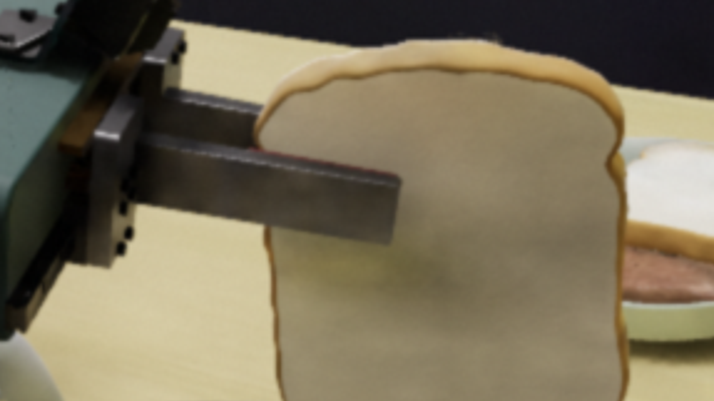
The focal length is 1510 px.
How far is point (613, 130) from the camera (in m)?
0.375
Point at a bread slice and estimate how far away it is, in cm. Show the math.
Pixel: (523, 165)
Edge pixels: (264, 237), (623, 237)
Apparent size = 623 − 264 = 359 px
Real size ≈ 9.4 cm
Distance = focal length × real size ÷ apparent size = 1510 × 9.4 ÷ 359 = 39.5 cm
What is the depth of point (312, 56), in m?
1.212
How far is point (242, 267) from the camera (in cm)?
90.6
